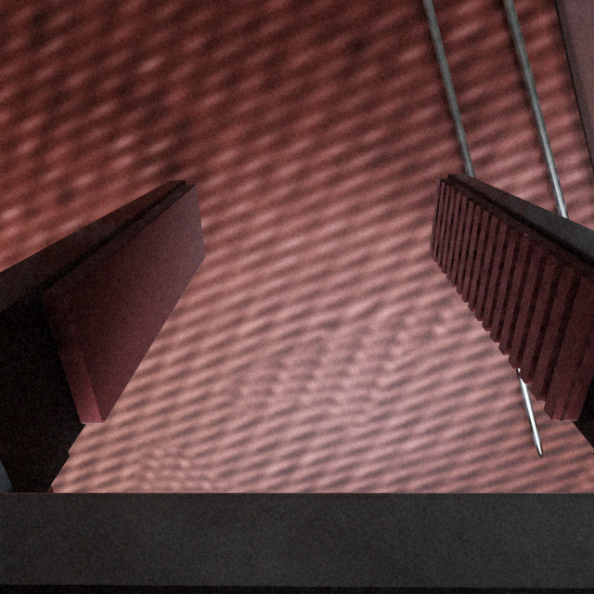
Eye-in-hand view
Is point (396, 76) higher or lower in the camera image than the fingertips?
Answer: Higher
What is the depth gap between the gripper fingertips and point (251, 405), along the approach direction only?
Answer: 0.5 centimetres
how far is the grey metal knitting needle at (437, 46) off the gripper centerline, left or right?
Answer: Right: 3.4 centimetres
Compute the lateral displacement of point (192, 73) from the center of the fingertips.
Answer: Left: 3.9 centimetres
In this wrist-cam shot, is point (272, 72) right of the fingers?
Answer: No
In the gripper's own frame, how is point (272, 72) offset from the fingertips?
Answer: Left: 1.4 centimetres / up: 3.7 centimetres / forward: 2.7 centimetres
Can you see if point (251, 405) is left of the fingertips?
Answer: Yes
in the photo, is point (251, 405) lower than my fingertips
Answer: Yes
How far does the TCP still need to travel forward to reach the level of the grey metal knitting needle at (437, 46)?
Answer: 2.1 centimetres
